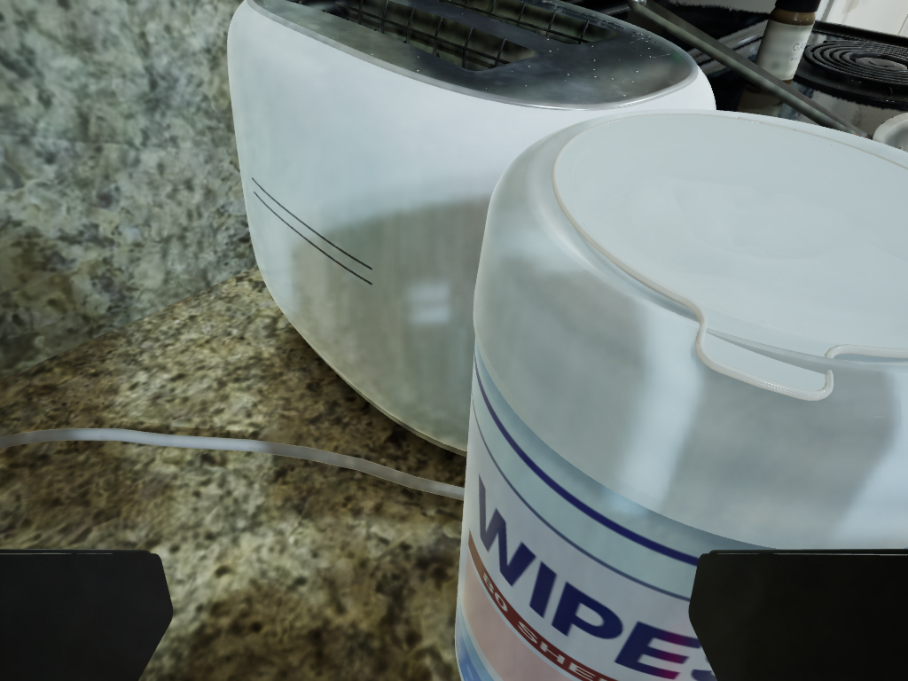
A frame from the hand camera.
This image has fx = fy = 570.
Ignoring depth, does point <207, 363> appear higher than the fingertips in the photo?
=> Yes.
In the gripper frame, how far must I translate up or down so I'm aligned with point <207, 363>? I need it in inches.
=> It's 3.5 inches down in the gripper's frame.
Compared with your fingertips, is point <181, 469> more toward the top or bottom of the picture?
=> Point <181, 469> is nearer the top of the picture than the fingertips.
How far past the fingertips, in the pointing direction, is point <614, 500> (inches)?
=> Point <614, 500>: 0.7 inches.
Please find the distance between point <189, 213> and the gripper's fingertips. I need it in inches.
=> Roughly 14.9 inches.
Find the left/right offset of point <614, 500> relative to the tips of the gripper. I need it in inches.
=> Approximately 1.2 inches right.
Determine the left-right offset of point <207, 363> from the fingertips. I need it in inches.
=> Roughly 6.2 inches left.
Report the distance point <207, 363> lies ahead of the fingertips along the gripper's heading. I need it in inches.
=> Point <207, 363>: 10.9 inches.
